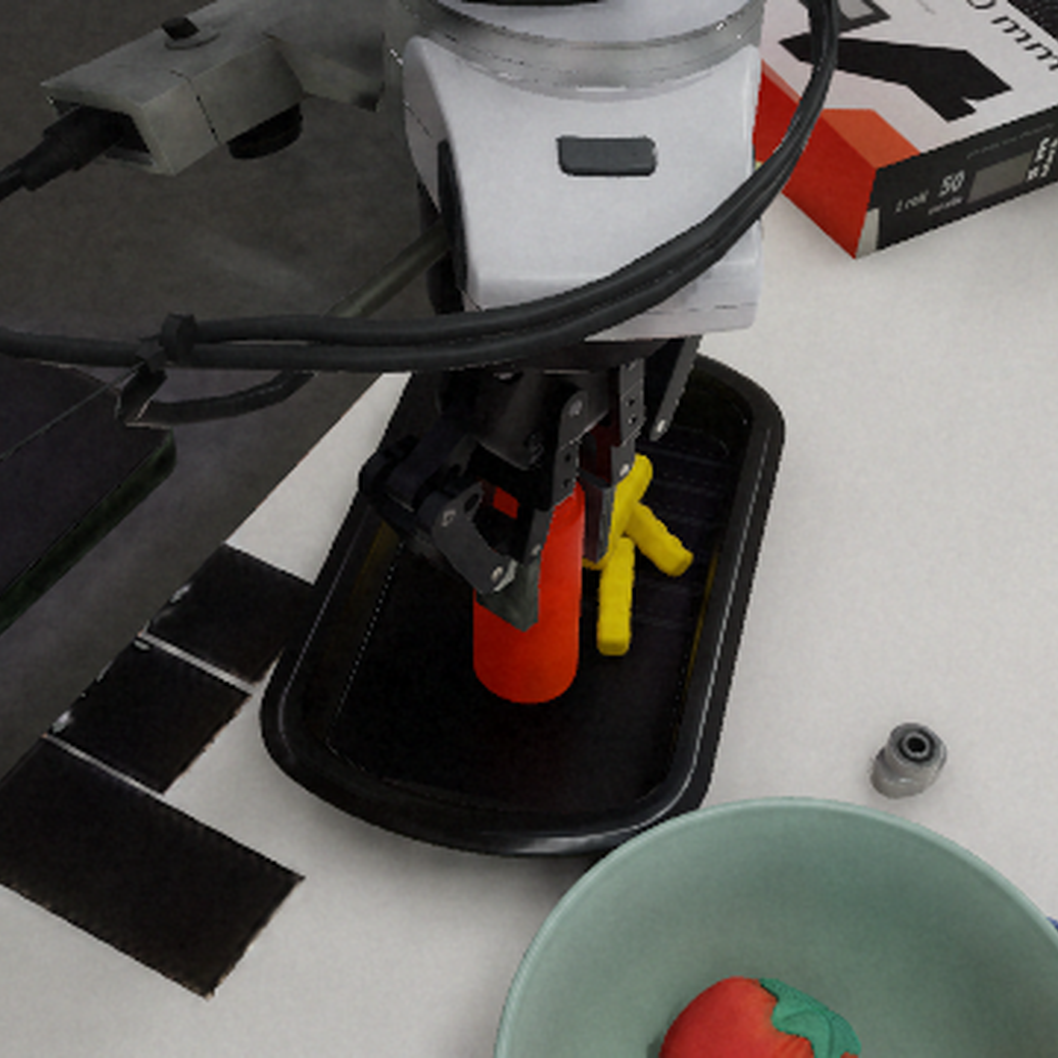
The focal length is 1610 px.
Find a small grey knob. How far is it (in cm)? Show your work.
Position in the image: (915, 753)
Opposite edges: (878, 791), (935, 735)
Span in the image = sqrt((935 - 878)^2 + (791 - 735)^2) = 80 px
Real span: about 2.9 cm
Depth = focal length * real span / span in the image = 1610 * 2.9 / 80 = 58.4 cm
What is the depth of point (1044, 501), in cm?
69.7
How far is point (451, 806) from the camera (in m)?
0.523
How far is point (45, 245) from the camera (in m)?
1.827
